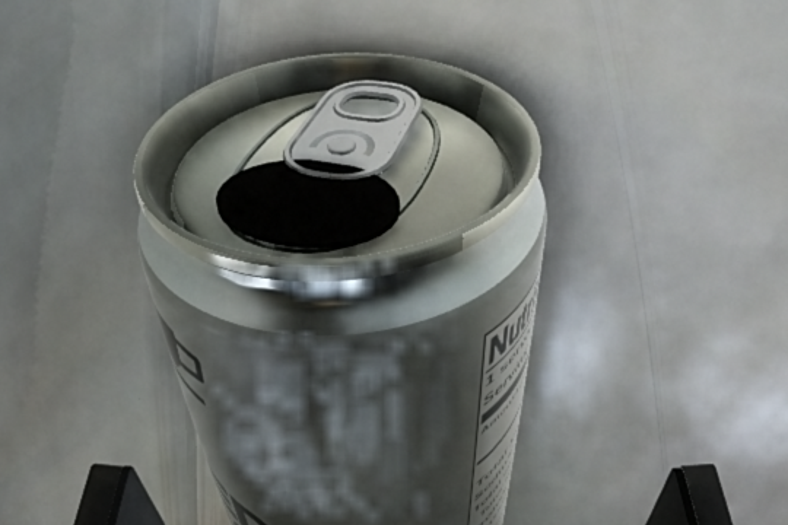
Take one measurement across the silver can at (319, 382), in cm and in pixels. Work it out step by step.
Physical size ≈ 4.9 cm
Edge pixels: (182, 390), (526, 371)
Size in the image = √((526 - 182)² + (390 - 371)²) = 345 px
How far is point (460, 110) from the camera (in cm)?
11.4
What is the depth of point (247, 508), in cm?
11.0
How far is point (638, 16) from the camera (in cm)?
10.5
